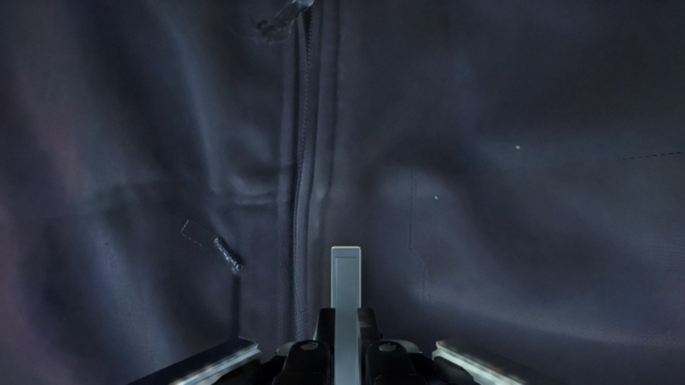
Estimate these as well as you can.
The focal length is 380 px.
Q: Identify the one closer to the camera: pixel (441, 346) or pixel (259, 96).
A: pixel (441, 346)
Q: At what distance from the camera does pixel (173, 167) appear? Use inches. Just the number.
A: 6.0
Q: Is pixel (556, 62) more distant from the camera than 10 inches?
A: no
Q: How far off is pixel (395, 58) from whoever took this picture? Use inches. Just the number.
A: 6.1
